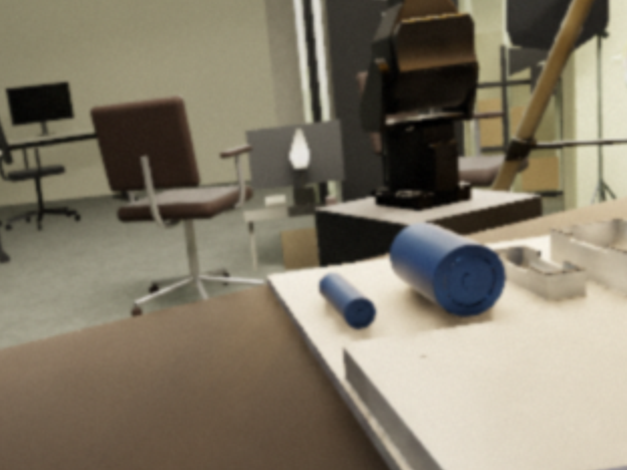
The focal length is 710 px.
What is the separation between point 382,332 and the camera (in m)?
0.319

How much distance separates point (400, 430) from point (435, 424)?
0.038 feet

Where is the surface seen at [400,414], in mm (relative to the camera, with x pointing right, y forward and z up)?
(24, 210, -52)

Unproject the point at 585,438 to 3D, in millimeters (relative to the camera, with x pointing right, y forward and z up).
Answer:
(67, 191, -52)

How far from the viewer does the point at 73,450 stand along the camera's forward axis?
240 millimetres

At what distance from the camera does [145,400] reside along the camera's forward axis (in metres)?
0.278

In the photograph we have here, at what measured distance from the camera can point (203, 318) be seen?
0.379m

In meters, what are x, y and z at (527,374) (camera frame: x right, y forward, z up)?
(0.064, 0.232, -0.044)

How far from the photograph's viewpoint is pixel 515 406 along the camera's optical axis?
0.211 m

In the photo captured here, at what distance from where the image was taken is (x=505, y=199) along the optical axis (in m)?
0.647

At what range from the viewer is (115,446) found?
0.241 m

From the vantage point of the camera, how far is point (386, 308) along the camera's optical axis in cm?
35.1

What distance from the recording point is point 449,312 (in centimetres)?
32.8
